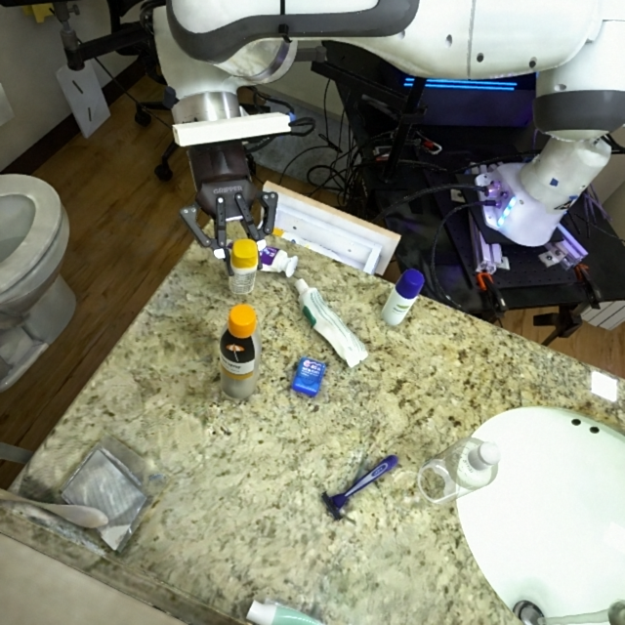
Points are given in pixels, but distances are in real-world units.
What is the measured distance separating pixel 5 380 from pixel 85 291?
0.385m

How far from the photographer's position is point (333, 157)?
2.217 metres

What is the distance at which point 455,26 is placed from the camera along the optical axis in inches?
17.70

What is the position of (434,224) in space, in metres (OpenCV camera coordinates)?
(0.283, -0.206, 1.081)

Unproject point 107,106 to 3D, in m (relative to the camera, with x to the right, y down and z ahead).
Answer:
(-0.950, -0.955, 2.159)

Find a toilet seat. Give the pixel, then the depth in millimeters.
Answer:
[42, 218], 1272 millimeters

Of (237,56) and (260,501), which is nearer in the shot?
(237,56)

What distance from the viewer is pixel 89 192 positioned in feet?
6.172

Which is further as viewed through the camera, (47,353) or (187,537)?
(47,353)

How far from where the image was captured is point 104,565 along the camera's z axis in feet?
1.550

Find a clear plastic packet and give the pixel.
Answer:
[123, 474]

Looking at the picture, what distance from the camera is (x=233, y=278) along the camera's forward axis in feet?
2.136

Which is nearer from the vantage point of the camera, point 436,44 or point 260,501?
point 436,44

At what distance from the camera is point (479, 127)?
4.305ft

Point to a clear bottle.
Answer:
(435, 478)

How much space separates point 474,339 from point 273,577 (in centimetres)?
47.9

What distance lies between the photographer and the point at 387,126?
4.093ft

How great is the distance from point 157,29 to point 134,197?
4.733 feet

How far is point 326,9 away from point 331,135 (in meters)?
1.952

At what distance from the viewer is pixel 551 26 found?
432 millimetres

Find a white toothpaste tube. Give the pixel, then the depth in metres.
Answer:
(343, 333), 0.722 metres
